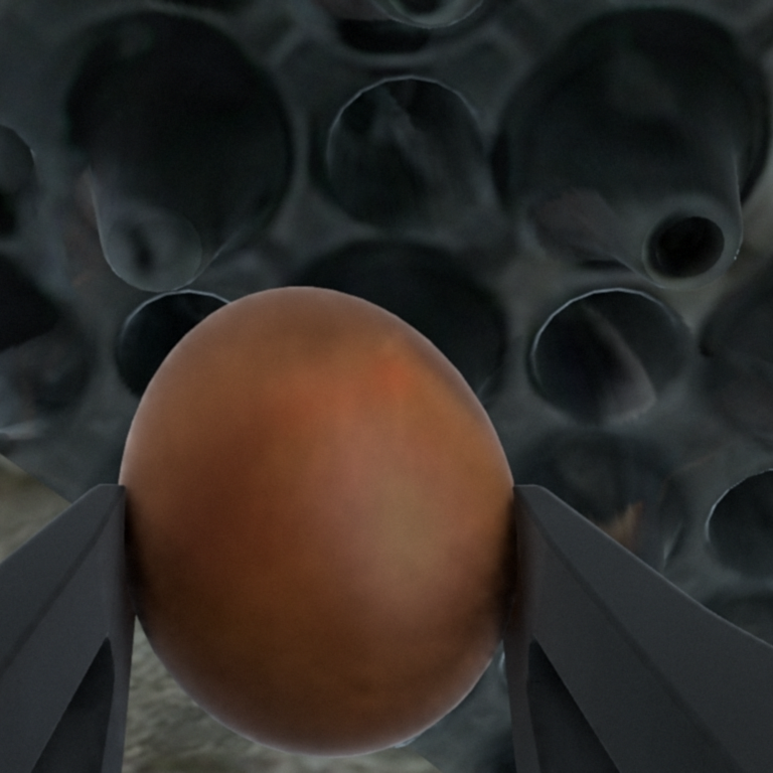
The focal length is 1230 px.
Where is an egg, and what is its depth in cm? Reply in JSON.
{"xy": [391, 490], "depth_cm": 10.0}
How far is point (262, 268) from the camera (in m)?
0.17
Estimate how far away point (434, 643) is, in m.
0.10
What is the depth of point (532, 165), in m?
0.16
